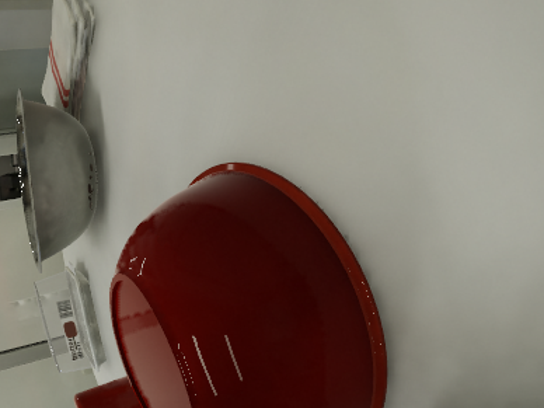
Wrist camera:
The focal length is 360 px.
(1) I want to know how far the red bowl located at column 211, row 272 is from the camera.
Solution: 11.1 cm
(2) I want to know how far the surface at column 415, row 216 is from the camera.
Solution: 10.0 cm
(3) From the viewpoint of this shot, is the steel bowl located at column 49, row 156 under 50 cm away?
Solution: yes
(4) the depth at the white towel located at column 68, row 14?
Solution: 29.6 cm
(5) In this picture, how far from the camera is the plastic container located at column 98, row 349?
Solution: 46.5 cm
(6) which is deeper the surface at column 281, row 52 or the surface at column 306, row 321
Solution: the surface at column 281, row 52
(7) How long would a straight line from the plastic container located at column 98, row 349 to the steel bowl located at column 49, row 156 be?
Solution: 33.1 cm
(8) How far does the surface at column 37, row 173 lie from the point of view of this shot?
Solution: 26.0 cm
